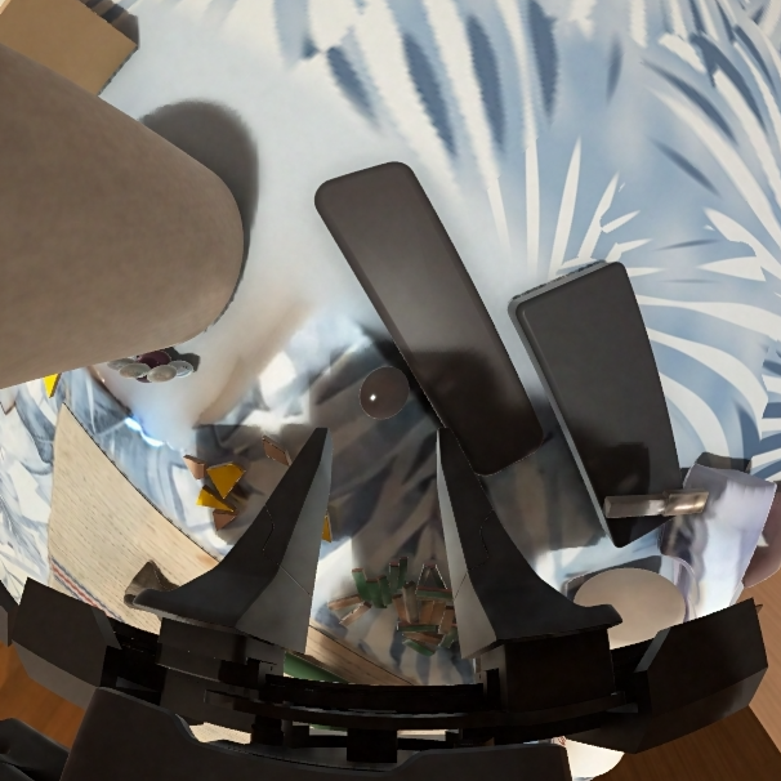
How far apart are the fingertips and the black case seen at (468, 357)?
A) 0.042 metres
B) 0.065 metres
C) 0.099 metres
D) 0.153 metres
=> A) 0.042 metres
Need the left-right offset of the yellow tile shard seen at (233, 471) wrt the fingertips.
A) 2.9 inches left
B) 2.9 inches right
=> A) 2.9 inches left
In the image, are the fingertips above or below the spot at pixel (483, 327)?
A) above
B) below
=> B) below
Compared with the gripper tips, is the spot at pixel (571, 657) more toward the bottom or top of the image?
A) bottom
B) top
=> A) bottom
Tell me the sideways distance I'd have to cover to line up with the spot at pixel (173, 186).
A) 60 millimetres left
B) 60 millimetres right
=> A) 60 millimetres left
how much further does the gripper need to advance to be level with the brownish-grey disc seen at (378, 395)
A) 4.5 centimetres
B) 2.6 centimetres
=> B) 2.6 centimetres
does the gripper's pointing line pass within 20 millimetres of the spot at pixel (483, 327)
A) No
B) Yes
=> A) No
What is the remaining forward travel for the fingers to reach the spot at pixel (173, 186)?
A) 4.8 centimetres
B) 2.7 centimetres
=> B) 2.7 centimetres
